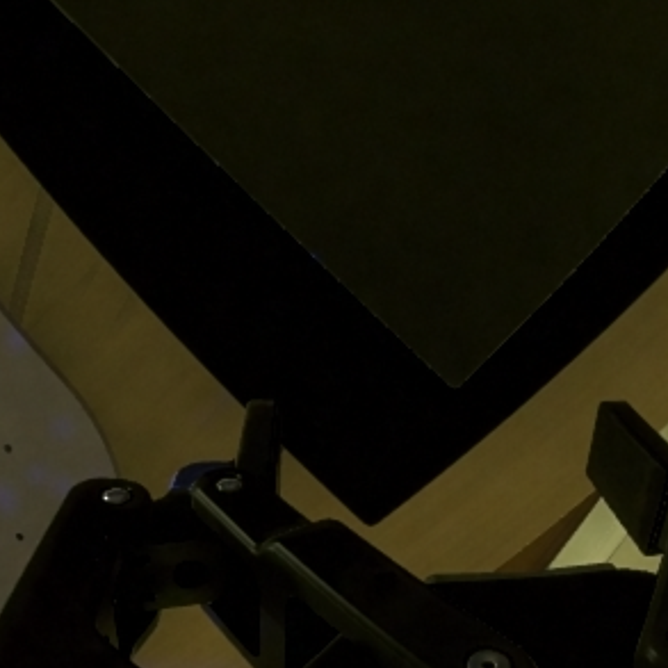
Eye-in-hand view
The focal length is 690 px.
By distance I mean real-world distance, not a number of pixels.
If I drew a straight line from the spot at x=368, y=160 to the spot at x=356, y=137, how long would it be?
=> Estimated: 0.7 cm.
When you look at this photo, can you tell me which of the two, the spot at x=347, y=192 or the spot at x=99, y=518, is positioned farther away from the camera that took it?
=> The spot at x=347, y=192, I'd say.
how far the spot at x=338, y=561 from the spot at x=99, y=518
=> 3.8 cm
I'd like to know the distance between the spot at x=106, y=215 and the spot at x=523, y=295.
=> I'd say 13.3 cm.
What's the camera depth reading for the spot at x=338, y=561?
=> The camera is 8.7 cm from the spot at x=338, y=561.
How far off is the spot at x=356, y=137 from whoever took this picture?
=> I'd say 18.4 cm.
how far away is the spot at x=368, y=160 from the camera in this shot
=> Close to 18.5 cm.
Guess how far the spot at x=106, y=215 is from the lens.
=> 21.4 cm.
